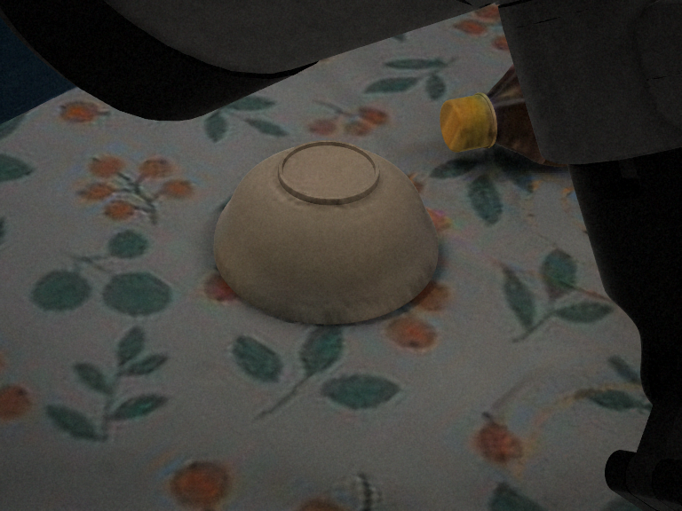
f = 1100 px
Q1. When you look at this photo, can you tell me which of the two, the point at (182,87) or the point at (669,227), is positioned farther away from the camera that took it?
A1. the point at (669,227)

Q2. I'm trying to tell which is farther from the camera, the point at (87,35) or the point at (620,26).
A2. the point at (620,26)

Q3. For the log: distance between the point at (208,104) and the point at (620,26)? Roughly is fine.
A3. 0.10 m

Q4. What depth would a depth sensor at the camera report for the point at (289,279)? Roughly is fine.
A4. 0.54 m

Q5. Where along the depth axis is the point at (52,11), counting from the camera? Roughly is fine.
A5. 0.23 m

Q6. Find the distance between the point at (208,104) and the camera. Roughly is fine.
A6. 0.26 m

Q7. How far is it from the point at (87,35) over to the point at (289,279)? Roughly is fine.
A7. 0.31 m

